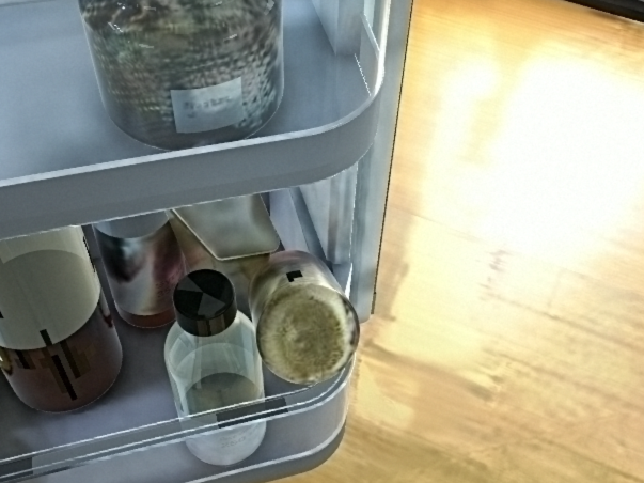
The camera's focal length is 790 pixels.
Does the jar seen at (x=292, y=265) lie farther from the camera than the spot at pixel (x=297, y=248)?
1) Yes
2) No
2)
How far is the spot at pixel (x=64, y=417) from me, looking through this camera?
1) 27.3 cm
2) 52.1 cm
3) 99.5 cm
2)
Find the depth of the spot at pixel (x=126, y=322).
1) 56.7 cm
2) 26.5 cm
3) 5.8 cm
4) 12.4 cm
1)
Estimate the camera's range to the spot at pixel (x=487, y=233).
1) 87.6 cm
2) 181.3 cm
2)
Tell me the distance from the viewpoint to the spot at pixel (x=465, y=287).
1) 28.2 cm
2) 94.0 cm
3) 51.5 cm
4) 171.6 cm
4)
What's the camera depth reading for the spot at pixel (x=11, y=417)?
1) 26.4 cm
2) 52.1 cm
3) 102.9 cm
2)
